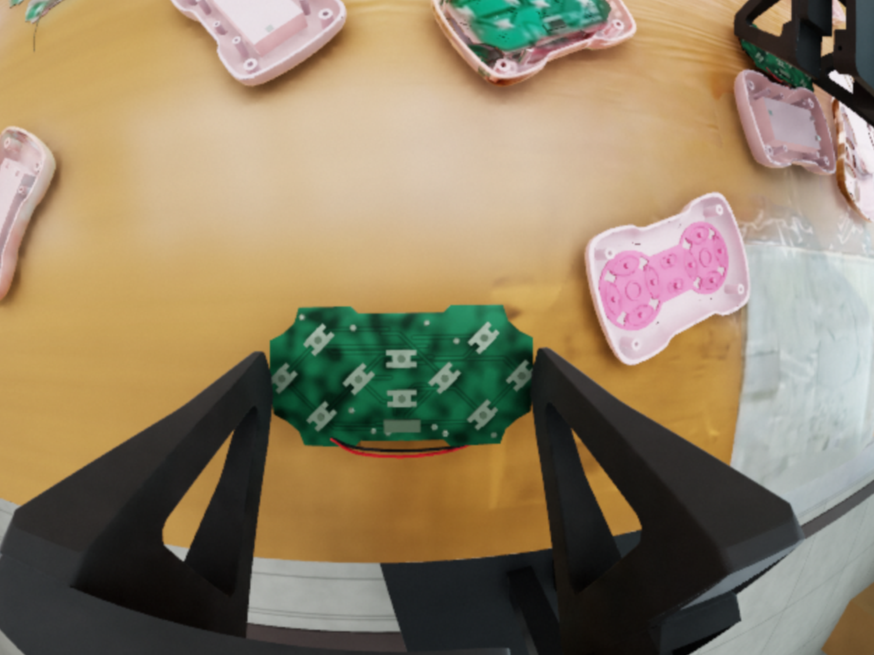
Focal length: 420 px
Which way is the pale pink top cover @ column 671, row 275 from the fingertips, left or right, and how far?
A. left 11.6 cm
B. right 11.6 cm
B
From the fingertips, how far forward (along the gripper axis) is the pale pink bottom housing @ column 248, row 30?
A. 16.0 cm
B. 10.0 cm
B
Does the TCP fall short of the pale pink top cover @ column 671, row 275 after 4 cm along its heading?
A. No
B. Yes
B
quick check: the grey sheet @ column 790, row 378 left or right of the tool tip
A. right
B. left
A
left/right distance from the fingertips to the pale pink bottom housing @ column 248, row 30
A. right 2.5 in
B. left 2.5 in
B
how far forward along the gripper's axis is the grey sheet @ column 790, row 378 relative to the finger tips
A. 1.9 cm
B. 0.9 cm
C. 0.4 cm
A
